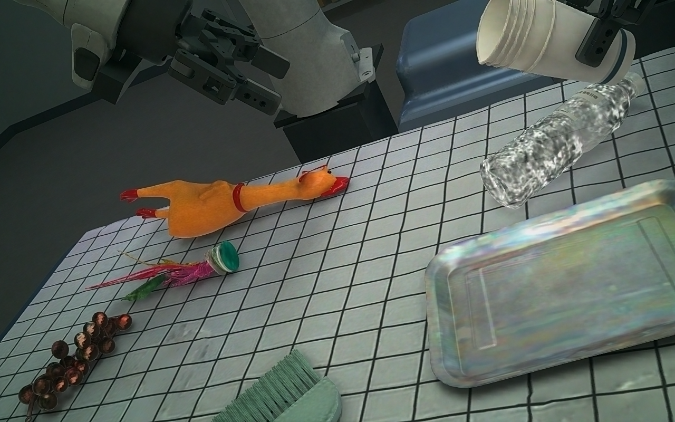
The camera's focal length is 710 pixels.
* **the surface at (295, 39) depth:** 1130 millimetres
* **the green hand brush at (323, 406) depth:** 611 millimetres
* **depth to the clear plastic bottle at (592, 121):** 732 millimetres
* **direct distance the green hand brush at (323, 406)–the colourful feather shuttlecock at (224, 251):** 315 millimetres
